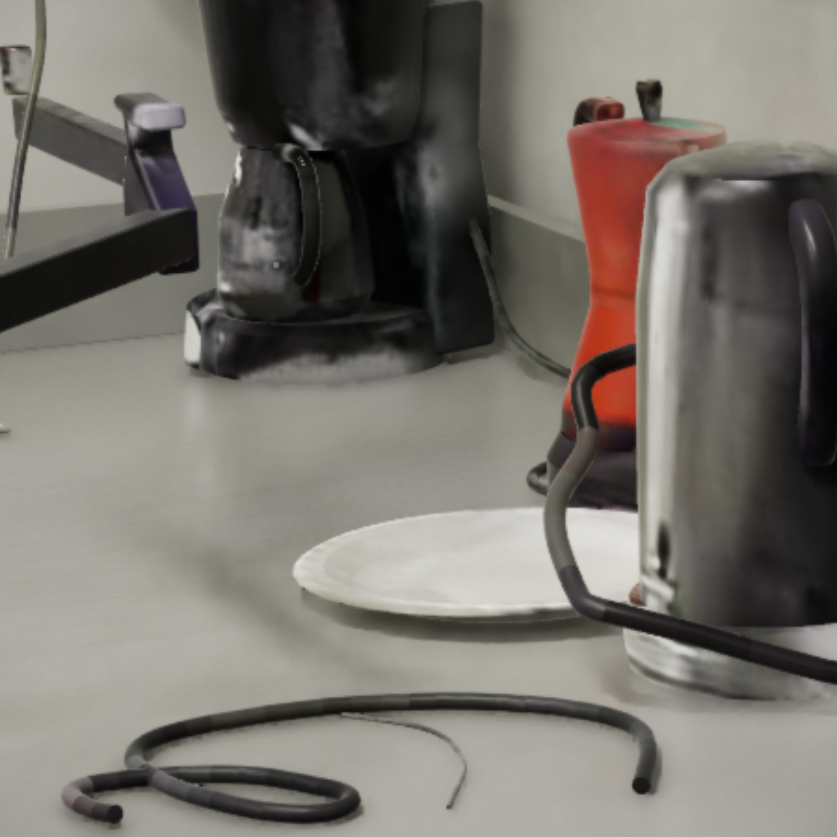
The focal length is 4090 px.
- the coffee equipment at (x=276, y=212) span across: 0.1m
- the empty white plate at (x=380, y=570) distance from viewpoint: 2.3m
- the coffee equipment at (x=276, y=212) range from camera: 2.8m
